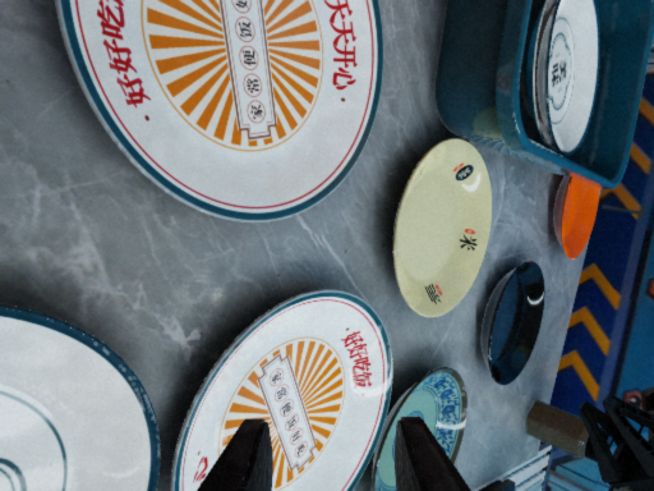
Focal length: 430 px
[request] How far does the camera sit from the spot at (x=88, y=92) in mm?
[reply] 159
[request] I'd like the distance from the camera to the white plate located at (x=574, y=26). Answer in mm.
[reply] 481
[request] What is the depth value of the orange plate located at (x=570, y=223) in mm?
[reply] 629
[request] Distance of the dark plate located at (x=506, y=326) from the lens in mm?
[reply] 525
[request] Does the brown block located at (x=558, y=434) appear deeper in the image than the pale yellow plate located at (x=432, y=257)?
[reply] yep
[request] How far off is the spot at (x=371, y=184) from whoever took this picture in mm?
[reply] 315
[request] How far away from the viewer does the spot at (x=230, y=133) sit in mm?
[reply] 221
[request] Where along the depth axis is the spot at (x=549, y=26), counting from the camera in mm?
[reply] 399
